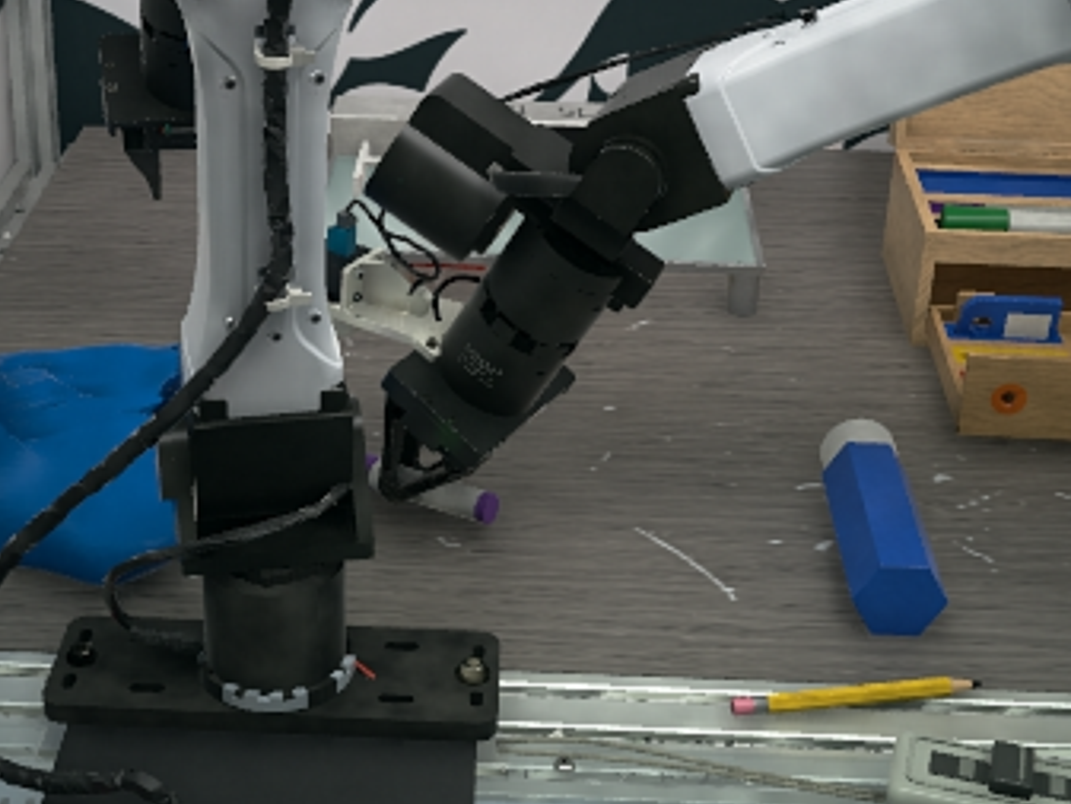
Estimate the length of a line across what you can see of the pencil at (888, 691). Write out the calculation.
Real span ≈ 12.1 cm
Edges: (731, 707), (981, 683)
Span in the image = √((981 - 731)² + (707 - 683)²) = 251 px
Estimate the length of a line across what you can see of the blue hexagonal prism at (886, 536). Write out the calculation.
Real span ≈ 4.3 cm
Edges: (839, 551), (924, 526)
Span in the image = √((924 - 839)² + (551 - 526)²) = 89 px
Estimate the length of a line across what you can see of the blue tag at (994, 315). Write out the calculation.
Real span ≈ 5.8 cm
Edges: (960, 314), (1057, 318)
Span in the image = √((1057 - 960)² + (318 - 314)²) = 97 px
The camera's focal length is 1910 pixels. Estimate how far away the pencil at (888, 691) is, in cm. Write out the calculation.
Depth = focal length × real span / span in the image = 1910 × 12.1 / 251 = 92.1 cm
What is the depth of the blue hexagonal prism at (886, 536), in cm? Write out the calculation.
Depth = focal length × real span / span in the image = 1910 × 4.3 / 89 = 92.3 cm
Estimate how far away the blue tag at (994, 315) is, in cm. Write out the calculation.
Depth = focal length × real span / span in the image = 1910 × 5.8 / 97 = 114.2 cm
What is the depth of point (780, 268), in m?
1.31
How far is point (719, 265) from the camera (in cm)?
122.7
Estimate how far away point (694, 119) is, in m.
0.83
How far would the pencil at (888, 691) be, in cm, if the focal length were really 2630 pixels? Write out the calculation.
Depth = focal length × real span / span in the image = 2630 × 12.1 / 251 = 126.8 cm
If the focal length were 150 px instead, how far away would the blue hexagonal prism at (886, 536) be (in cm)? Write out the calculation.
Depth = focal length × real span / span in the image = 150 × 4.3 / 89 = 7.2 cm
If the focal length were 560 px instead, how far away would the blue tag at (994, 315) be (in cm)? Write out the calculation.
Depth = focal length × real span / span in the image = 560 × 5.8 / 97 = 33.5 cm
